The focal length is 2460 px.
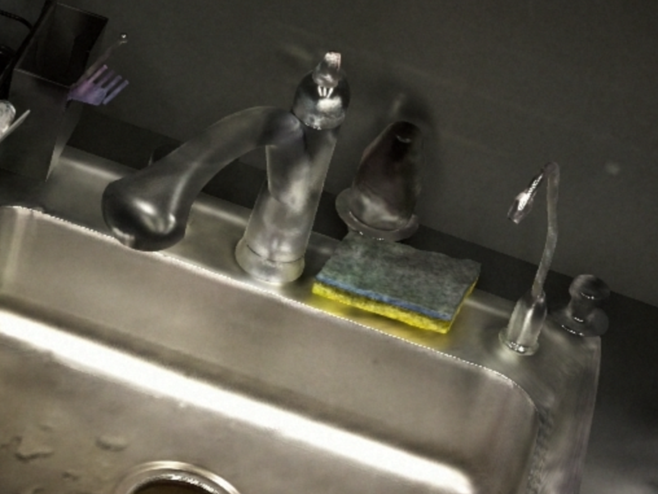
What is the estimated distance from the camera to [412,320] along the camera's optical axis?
6.449 feet

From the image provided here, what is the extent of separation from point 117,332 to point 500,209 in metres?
0.337

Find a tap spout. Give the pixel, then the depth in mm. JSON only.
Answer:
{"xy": [149, 222], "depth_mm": 1697}

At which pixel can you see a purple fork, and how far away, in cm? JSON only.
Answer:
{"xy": [92, 92], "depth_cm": 186.8}

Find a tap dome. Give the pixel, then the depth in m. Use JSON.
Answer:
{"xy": [321, 96], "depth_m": 1.870}

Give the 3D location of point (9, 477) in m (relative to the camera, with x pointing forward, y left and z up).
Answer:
(1.897, 0.246, -0.178)

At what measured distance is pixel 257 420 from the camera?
2016 millimetres

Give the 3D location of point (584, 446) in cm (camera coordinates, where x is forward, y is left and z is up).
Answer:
(190.8, -19.9, -15.5)

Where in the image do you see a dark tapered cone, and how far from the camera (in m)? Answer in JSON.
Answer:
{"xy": [373, 183], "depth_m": 1.998}

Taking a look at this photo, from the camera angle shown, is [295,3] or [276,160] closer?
[276,160]

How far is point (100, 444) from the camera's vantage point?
6.421ft

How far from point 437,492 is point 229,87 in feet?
1.235

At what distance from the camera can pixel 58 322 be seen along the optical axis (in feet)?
6.630

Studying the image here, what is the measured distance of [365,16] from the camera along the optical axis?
198.5 cm

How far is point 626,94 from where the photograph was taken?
197.7 centimetres

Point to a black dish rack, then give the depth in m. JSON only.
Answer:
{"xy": [49, 53], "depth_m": 1.958}

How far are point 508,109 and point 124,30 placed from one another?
1.064 feet

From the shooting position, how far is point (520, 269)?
6.806 feet

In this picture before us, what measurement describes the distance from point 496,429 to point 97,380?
12.88 inches

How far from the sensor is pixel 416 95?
2.017 metres
